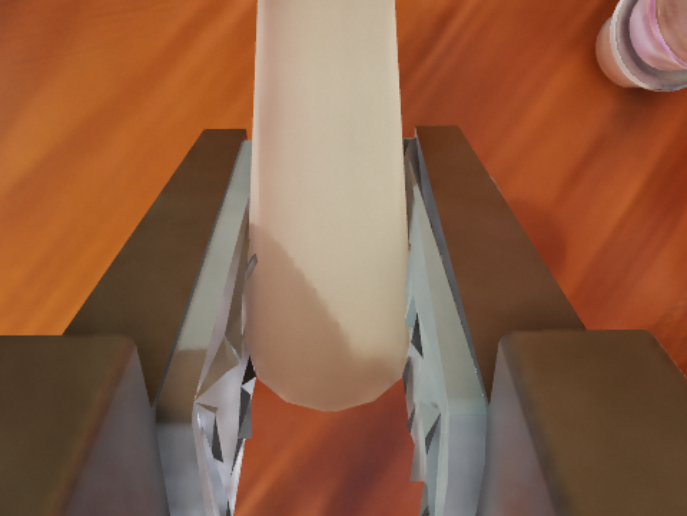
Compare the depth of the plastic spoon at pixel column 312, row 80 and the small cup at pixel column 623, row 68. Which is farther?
The small cup is further.
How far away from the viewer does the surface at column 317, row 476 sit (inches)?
About 10.0 in.
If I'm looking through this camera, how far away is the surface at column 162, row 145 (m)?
Depth: 0.240 m.
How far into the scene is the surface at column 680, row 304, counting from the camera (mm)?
Depth: 270 mm.
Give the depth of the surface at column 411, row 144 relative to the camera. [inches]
Maybe 2.5 in.
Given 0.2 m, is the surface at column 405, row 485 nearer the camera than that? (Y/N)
N
